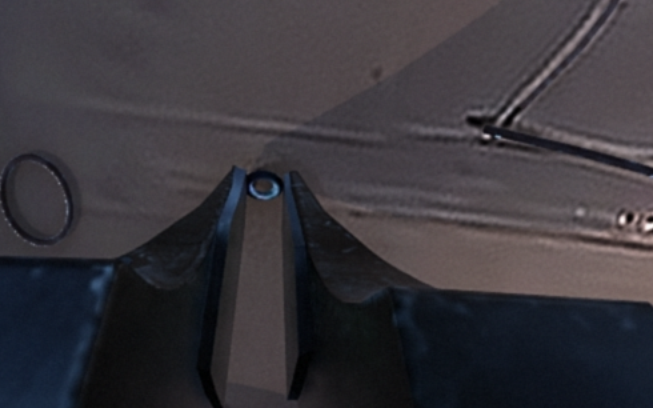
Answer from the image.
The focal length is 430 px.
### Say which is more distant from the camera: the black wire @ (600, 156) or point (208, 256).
The black wire @ (600, 156)

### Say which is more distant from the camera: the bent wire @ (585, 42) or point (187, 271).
The bent wire @ (585, 42)

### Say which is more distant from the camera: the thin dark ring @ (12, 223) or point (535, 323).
The thin dark ring @ (12, 223)

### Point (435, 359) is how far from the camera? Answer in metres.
About 0.031m

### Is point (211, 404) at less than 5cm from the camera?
No

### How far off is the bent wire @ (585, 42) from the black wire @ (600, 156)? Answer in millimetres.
About 39mm

